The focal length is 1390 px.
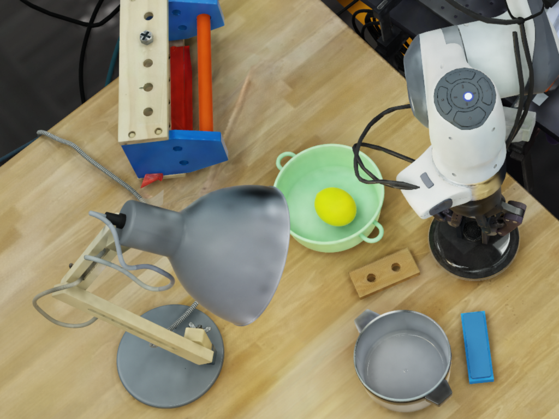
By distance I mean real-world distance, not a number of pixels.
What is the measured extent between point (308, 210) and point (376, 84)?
22.6 centimetres

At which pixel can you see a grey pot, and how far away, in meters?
(407, 339), 1.842 meters

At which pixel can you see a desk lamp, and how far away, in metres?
(249, 250), 1.424 metres

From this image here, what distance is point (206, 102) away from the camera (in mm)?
1980

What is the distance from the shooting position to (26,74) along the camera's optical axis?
10.097 ft

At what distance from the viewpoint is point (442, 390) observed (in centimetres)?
174.6

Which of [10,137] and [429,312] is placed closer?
[429,312]

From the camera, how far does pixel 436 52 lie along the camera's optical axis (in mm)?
1599

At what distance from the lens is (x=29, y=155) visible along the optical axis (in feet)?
6.792

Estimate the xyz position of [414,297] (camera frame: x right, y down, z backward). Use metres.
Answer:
(0.181, 0.119, -1.871)

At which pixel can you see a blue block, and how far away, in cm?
[476,339], 181.6 cm

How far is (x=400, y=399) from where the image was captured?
1745 millimetres

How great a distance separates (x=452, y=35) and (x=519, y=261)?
393mm

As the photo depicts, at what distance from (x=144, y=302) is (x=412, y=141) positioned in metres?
0.444

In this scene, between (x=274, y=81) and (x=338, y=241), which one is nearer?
(x=338, y=241)

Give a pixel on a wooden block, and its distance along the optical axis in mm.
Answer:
[383, 265], 1889 mm

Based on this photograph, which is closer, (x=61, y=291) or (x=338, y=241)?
(x=61, y=291)

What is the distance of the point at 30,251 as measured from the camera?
1996mm

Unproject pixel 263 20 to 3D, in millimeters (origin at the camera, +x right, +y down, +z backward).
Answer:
(-24, -288, -2114)

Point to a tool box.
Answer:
(142, 120)

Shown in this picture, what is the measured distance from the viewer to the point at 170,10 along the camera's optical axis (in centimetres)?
203.9

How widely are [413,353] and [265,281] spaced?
460 mm
